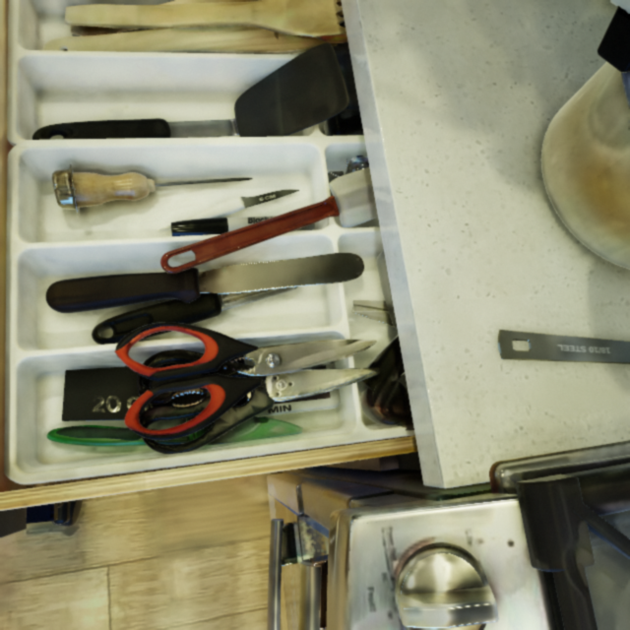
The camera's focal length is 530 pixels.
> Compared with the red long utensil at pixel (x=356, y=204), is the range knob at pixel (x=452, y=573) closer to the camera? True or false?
true
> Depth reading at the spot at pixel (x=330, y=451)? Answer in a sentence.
Measured from the camera, the spot at pixel (x=330, y=451) is 398 millimeters away.
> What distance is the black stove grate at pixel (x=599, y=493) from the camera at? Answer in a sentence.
The camera sees the black stove grate at pixel (x=599, y=493) at a depth of 298 millimeters.
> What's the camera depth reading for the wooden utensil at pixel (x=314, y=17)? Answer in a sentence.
The picture puts the wooden utensil at pixel (x=314, y=17) at a depth of 535 millimeters.
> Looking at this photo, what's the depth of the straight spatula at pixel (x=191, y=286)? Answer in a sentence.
The distance between the camera and the straight spatula at pixel (x=191, y=286) comes out to 464 millimeters.
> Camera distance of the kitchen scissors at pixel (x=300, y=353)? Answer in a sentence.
As far as I can tell, the kitchen scissors at pixel (x=300, y=353) are 451 millimeters from the camera.
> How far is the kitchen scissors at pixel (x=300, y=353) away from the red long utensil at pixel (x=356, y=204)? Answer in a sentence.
The 3D distance between the kitchen scissors at pixel (x=300, y=353) and the red long utensil at pixel (x=356, y=204) comes to 153 millimeters.
